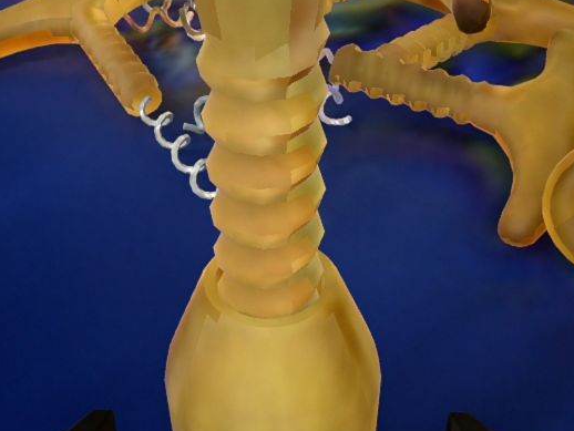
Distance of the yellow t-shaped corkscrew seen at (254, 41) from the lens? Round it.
0.06 m.
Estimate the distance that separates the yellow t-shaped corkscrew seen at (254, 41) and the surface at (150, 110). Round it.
0.15 m.
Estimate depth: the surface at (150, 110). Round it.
0.21 m.
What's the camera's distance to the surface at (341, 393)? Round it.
0.09 m.
